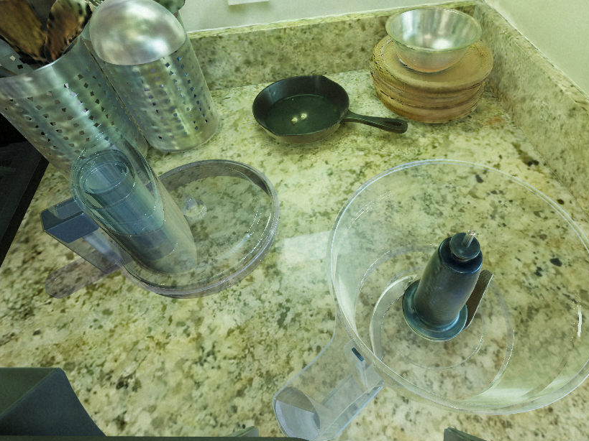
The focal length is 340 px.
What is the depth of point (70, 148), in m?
0.439
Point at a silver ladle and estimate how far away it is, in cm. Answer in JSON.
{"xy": [131, 20], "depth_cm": 32.0}
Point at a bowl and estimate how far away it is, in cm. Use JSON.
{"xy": [422, 27], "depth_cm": 56.5}
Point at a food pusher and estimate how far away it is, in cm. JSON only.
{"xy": [134, 197], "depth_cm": 30.9}
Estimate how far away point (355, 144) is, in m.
0.546
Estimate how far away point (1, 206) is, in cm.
45.5
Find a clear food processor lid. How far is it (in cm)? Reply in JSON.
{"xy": [211, 196], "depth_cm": 43.7}
